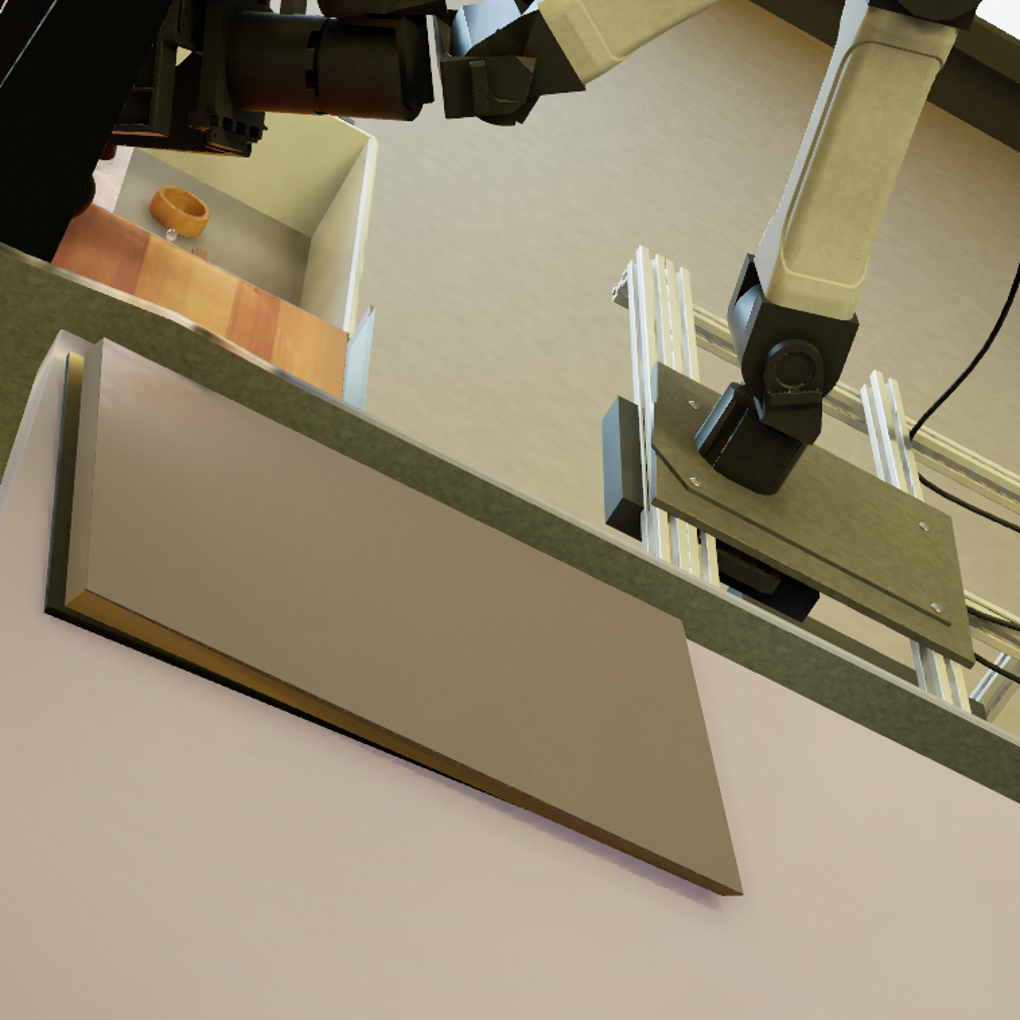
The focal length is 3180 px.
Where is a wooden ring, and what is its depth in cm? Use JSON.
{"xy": [187, 220], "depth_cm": 221.3}
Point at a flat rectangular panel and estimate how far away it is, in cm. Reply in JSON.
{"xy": [506, 639], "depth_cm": 139.1}
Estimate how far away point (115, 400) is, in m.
1.38
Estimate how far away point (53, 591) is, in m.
1.24
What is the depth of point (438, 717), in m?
1.30
